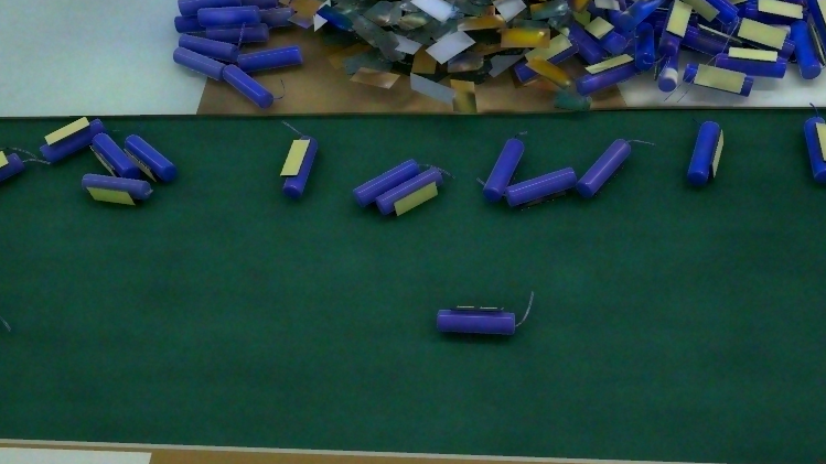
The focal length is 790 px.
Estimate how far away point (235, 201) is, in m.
0.781
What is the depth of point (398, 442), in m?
0.646
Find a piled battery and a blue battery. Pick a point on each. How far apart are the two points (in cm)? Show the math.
Piled battery: at (805, 51), depth ≈ 77.7 cm
Blue battery: at (62, 150), depth ≈ 81.5 cm
Difference in the image plane ≈ 75.2 cm
Depth difference = 81.5 − 77.7 = 3.8 cm
Total distance = √(difference in the image plane² + depth difference²) = √(75.2² + 3.8²) = 75.3 cm
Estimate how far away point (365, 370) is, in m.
0.680
